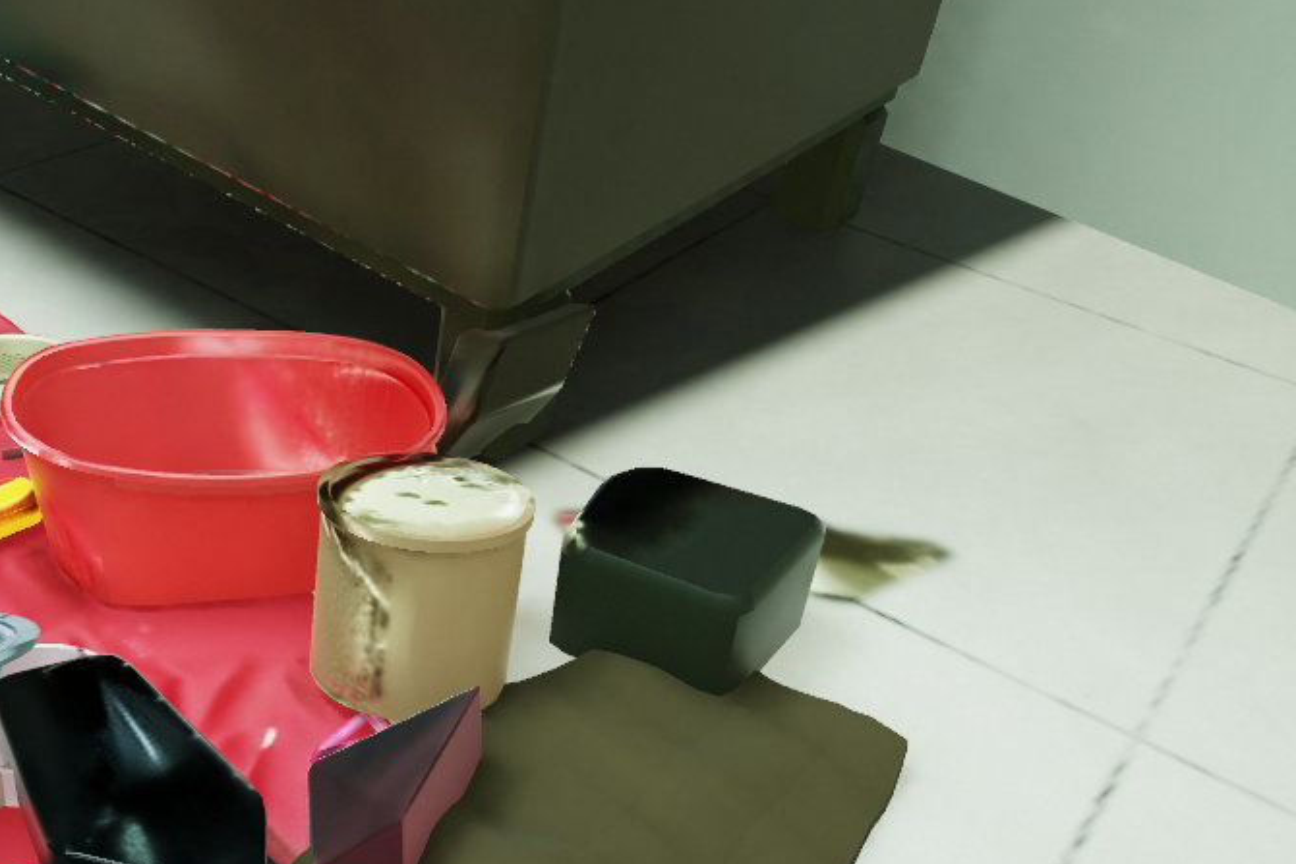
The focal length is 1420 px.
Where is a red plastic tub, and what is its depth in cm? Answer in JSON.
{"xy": [140, 428], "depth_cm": 67.6}
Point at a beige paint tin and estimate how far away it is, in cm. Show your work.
Position in the image: (424, 644)
Endpoints: (315, 581), (518, 591)
Size in pixels = sqrt((518 - 315)**2 + (591 - 581)**2) = 203 px
Actual size ~ 8.1 cm
Distance from the camera = focal length * actual size / size in pixels = 1420 * 8.1 / 203 = 56.7 cm
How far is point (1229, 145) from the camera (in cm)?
98.7
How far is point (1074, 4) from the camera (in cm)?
103.2
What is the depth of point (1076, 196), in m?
1.081
